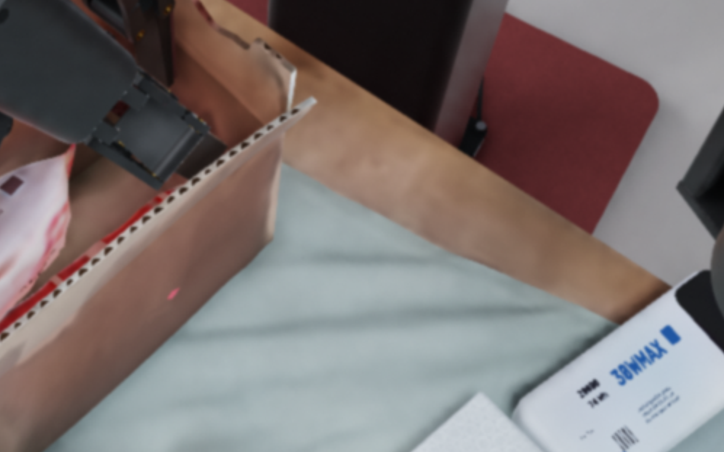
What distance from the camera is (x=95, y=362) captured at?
0.71 meters

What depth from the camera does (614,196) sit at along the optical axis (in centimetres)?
144.8

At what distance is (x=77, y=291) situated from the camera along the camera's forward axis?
0.60 meters

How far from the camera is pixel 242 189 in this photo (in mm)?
707

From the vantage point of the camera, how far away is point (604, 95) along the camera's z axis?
1.45 m

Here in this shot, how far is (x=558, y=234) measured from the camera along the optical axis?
0.84 m

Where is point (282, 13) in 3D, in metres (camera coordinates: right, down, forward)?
(-0.062, -0.164, 1.084)

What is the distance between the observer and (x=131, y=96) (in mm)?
507

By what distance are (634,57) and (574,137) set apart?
0.499ft

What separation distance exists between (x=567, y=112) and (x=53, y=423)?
2.740ft

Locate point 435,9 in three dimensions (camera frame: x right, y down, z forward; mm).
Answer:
(51, -151, 983)

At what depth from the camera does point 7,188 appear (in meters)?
0.69

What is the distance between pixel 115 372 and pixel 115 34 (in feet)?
0.60

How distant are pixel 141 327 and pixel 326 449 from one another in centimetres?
12.5

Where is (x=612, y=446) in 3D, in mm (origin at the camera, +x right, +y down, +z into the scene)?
(134, 119, 753)

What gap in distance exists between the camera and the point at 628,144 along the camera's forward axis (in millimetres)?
1430
